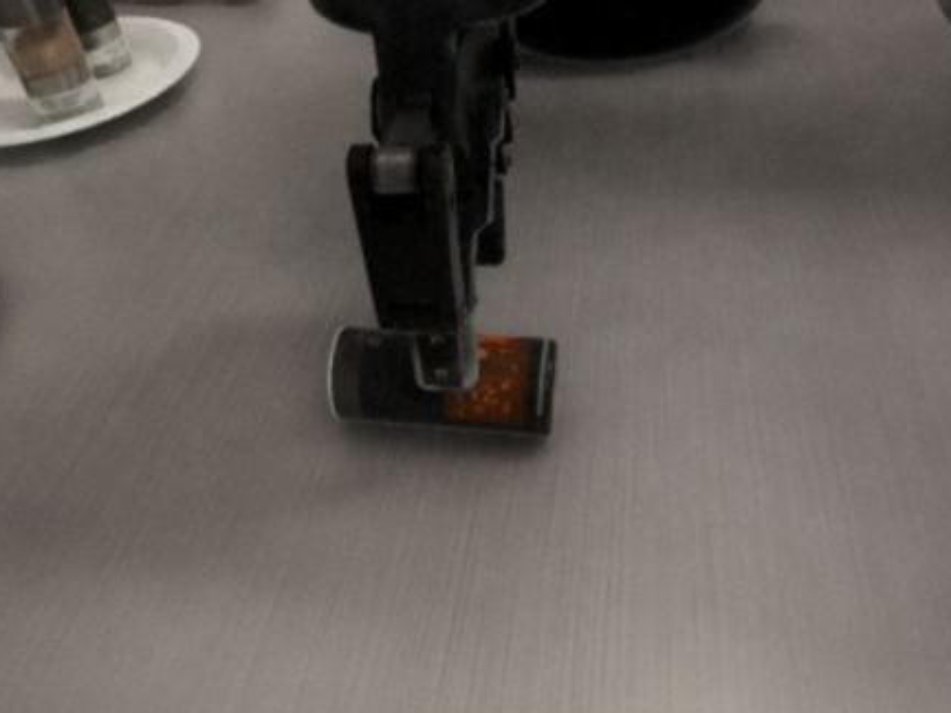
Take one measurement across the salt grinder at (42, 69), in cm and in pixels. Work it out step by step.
Actual span ≈ 4.8 cm
Edges: (20, 79), (83, 53)
Span in pixels = √((83 − 20)² + (79 − 53)²) = 68 px
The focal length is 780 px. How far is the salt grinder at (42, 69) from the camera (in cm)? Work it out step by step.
Distance = focal length × actual span / span in pixels = 780 × 4.8 / 68 = 55.1 cm
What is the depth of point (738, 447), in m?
0.311
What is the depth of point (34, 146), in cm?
57.6
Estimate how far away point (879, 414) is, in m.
0.315
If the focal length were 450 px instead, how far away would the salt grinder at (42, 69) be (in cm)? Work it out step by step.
Distance = focal length × actual span / span in pixels = 450 × 4.8 / 68 = 31.8 cm
